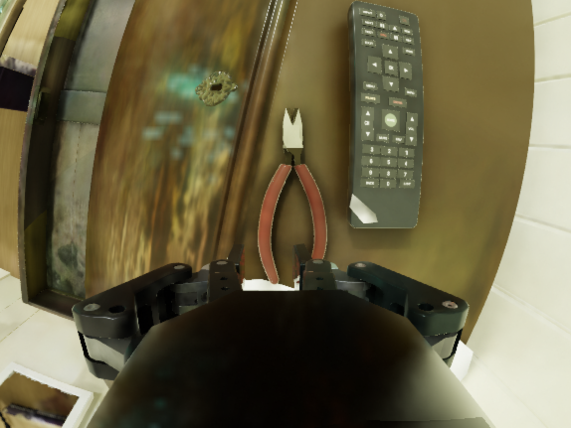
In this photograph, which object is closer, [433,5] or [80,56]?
[433,5]

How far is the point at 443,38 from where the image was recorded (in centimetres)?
21.1

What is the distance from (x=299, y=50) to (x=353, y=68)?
4.5 cm

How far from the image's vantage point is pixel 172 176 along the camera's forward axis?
0.848 ft

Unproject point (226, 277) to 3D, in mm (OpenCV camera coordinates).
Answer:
(-21, 23, 104)

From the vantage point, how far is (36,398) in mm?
593

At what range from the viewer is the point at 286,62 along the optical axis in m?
0.201

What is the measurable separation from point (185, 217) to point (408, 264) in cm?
19.5

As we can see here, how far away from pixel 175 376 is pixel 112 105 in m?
0.449

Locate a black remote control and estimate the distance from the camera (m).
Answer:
(371, 174), 0.195 m

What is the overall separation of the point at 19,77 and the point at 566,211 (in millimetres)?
1032

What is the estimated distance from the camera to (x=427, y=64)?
21.3 cm

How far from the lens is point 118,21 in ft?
1.563

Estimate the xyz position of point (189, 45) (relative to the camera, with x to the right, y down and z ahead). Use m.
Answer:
(-0.091, -0.167, 0.253)

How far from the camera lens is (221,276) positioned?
0.105m

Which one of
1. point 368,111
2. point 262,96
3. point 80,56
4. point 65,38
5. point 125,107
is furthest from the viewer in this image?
point 80,56

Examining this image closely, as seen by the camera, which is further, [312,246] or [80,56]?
[80,56]

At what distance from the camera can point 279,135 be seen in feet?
0.691
